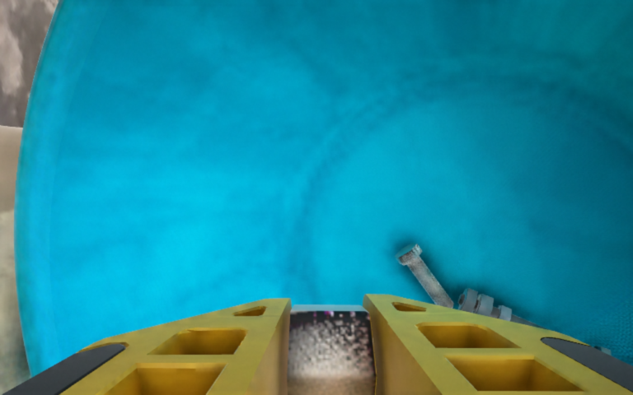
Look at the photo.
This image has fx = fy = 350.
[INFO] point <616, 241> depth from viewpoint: 0.160 m
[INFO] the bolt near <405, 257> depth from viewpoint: 0.187 m
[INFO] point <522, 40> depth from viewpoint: 0.142 m
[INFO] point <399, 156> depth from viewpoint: 0.192 m
